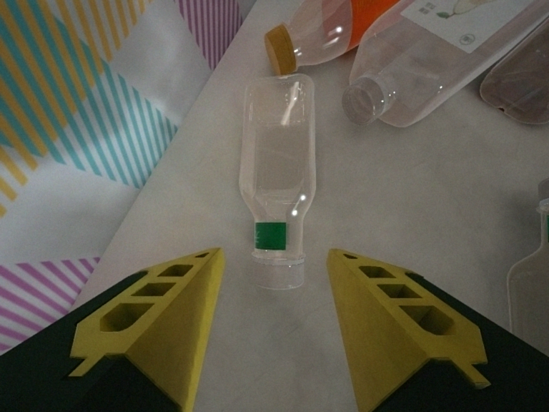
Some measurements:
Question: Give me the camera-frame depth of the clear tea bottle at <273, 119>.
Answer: The clear tea bottle at <273, 119> sits about 122 mm away.

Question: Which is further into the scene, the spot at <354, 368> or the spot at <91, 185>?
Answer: The spot at <91, 185> lies farther out.

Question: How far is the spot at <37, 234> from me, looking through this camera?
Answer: It's about 137 mm away.

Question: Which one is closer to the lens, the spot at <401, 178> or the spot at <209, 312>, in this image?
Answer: The closer one is the spot at <209, 312>.

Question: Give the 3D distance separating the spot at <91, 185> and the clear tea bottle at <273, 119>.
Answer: I'd say 179 mm.

